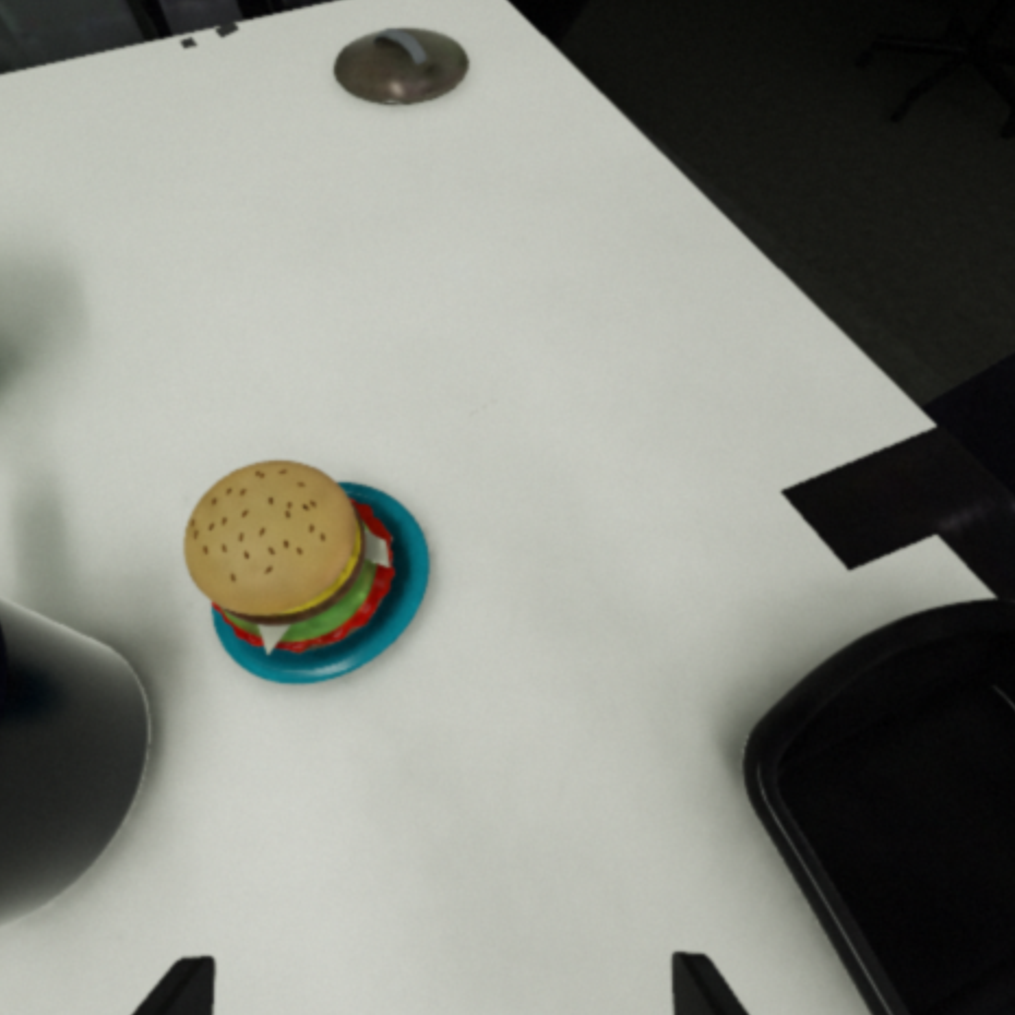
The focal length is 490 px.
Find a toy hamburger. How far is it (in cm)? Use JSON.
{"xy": [278, 551], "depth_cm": 17.3}
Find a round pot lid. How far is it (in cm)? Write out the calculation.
Position in the image: (372, 79)
Opposite edges: (333, 66), (468, 66)
Span in pixels = 468 − 333 = 135 px
Real span ≈ 11.4 cm
Depth = focal length × real span / span in pixels = 490 × 11.4 / 135 = 41.4 cm
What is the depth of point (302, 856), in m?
0.194
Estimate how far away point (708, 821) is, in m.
0.198
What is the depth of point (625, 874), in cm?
19.1
